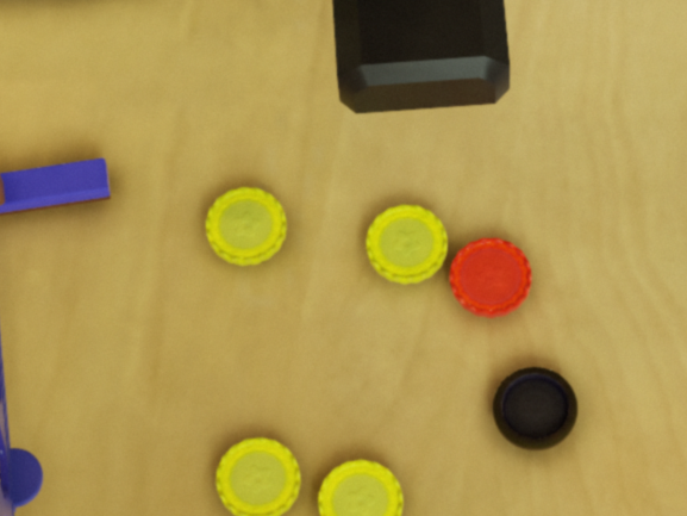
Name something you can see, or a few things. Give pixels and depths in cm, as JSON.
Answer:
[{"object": "red disc", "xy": [474, 275], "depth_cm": 95.8}, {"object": "yellow disc", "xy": [397, 258], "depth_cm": 96.3}]

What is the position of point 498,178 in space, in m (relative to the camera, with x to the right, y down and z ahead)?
(0.062, -0.032, 0.979)

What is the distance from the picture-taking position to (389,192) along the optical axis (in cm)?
97.9

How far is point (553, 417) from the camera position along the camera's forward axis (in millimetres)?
935

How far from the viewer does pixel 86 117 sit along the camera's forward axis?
99.9 centimetres

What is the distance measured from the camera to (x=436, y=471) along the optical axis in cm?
93.4

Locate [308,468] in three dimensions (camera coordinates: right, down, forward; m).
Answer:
(-0.013, 0.080, 0.937)

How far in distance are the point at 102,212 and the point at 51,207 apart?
2.1cm

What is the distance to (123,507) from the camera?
0.94 m

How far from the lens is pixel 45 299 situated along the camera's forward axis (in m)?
0.97

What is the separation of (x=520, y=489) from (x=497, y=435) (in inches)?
0.90

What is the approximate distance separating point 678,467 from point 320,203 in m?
0.18

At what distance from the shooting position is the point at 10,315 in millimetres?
968

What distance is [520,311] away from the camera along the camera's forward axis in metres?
0.96

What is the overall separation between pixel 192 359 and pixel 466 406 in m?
0.11

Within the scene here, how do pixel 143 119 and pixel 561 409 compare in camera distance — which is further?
pixel 143 119
